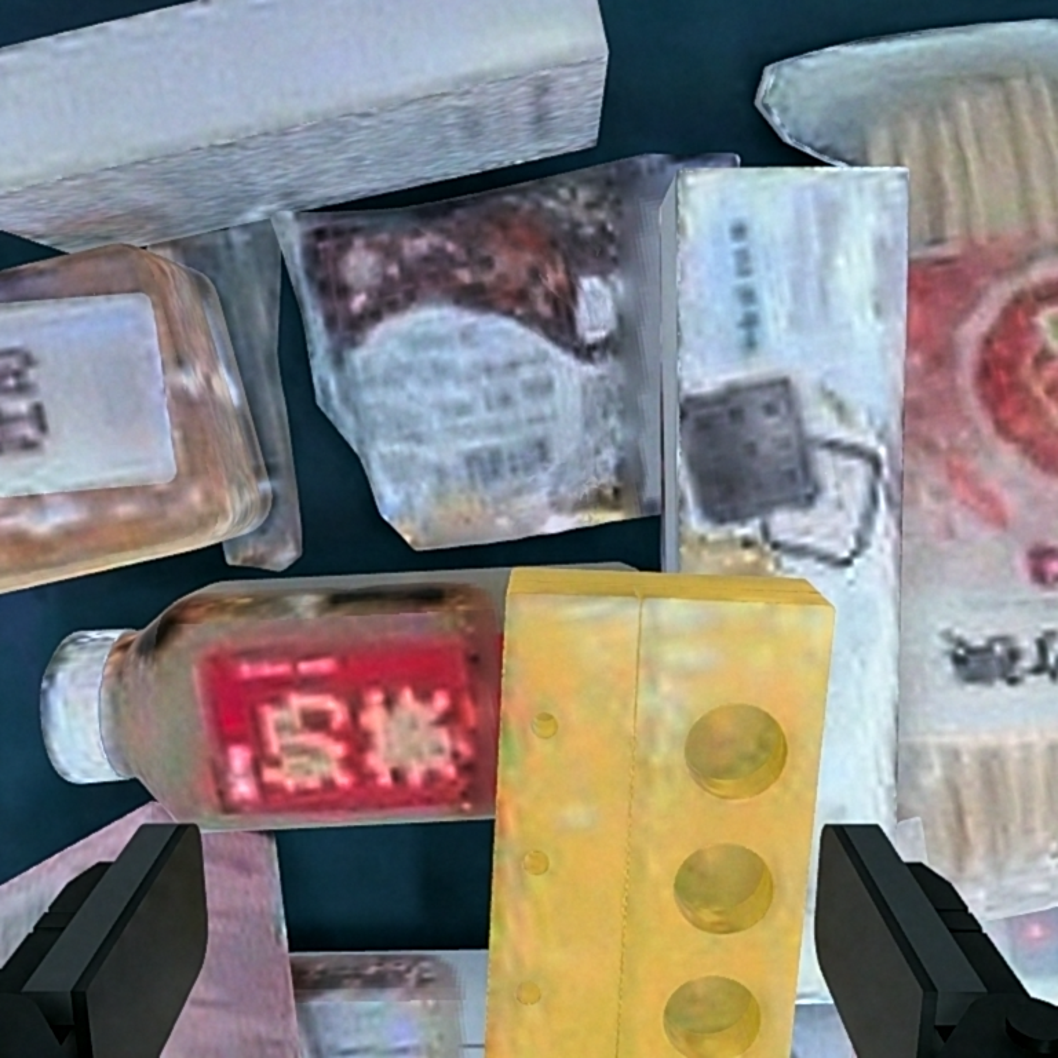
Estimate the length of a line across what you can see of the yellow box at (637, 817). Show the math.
Physical span: about 6.8 cm
Endpoints: (496, 810), (814, 826)
Apparent span = sqrt((814 - 496)^2 + (826 - 810)^2) = 318 px
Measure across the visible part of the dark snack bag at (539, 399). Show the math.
Physical span: about 9.7 cm
Endpoints: (507, 185), (560, 531)
Apparent span = sqrt((560 - 507)^2 + (531 - 185)^2) = 350 px
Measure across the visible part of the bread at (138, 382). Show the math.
Physical span: about 7.5 cm
Endpoints: (130, 244), (150, 559)
Apparent span = sqrt((150 - 130)^2 + (559 - 244)^2) = 316 px
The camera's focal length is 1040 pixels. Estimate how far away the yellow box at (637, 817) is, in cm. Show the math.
Depth = focal length * physical span / apparent span = 1040 * 6.8 / 318 = 22.2 cm
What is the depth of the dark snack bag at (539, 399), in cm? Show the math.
Depth = focal length * physical span / apparent span = 1040 * 9.7 / 350 = 28.8 cm
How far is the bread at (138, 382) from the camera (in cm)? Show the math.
Depth = focal length * physical span / apparent span = 1040 * 7.5 / 316 = 24.7 cm
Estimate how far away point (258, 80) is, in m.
0.220
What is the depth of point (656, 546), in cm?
30.1
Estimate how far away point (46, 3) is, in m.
0.290
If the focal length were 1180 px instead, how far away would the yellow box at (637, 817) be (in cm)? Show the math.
Depth = focal length * physical span / apparent span = 1180 * 6.8 / 318 = 25.2 cm
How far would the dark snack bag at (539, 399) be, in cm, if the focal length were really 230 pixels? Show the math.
Depth = focal length * physical span / apparent span = 230 * 9.7 / 350 = 6.4 cm
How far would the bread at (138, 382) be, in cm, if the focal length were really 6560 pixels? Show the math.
Depth = focal length * physical span / apparent span = 6560 * 7.5 / 316 = 155.7 cm
